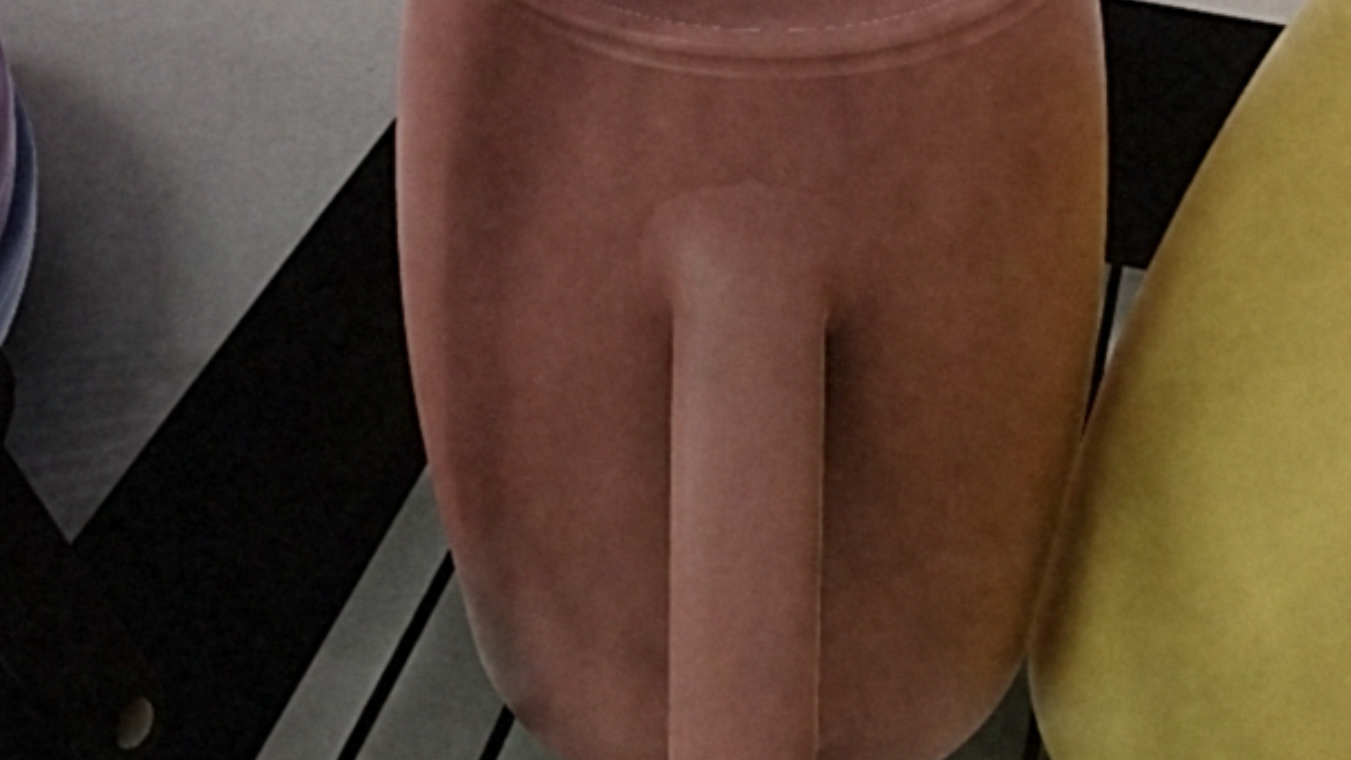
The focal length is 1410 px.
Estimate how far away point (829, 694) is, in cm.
15.9
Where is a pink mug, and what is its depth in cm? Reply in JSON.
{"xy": [823, 32], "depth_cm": 11.0}
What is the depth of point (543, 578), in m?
0.151
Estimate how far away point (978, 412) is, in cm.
13.6
